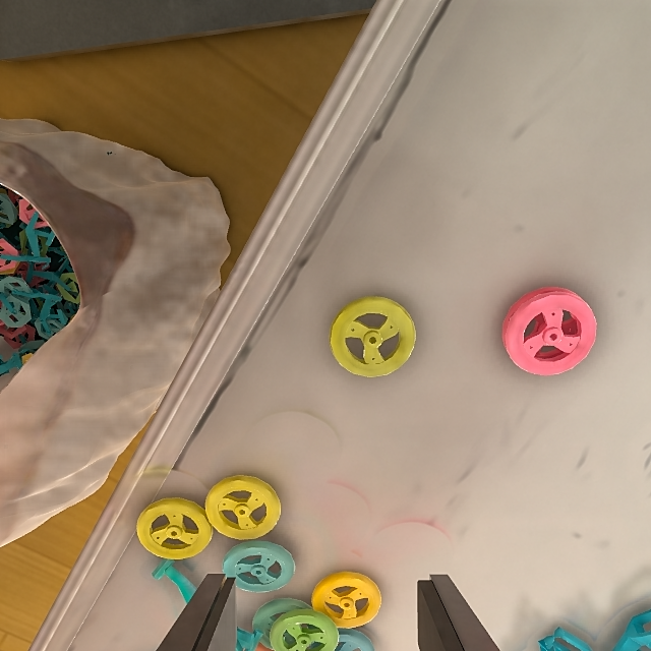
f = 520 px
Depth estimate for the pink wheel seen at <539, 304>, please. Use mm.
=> 174 millimeters.
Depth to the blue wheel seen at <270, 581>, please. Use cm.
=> 22.4 centimeters.
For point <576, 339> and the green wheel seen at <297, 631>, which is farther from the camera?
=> The green wheel seen at <297, 631>.
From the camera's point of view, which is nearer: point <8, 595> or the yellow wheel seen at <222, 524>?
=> The yellow wheel seen at <222, 524>.
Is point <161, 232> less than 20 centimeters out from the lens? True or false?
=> False.
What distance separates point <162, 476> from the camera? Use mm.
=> 209 millimeters.
